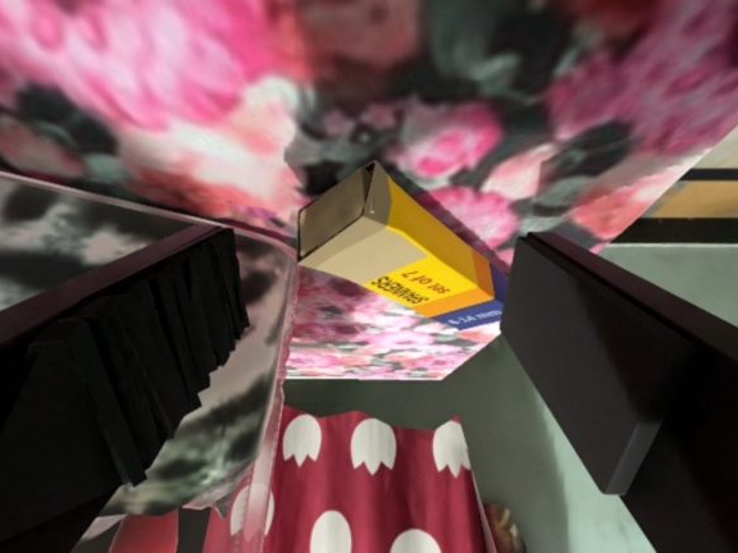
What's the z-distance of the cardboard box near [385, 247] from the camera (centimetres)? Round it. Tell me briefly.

The cardboard box near [385, 247] sits 10 cm from the camera.

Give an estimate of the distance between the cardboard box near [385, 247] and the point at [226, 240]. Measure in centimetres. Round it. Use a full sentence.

The point at [226, 240] lies at a distance from the cardboard box near [385, 247] of about 5 cm.

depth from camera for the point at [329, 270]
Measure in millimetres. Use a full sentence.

Seen from the camera, the point at [329, 270] lies at a depth of 116 mm.

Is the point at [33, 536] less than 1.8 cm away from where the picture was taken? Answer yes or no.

No

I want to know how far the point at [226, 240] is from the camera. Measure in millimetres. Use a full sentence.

The camera sees the point at [226, 240] at a depth of 74 mm.

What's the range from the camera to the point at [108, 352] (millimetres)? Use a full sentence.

Relative to the camera, the point at [108, 352] sits at a depth of 43 mm.

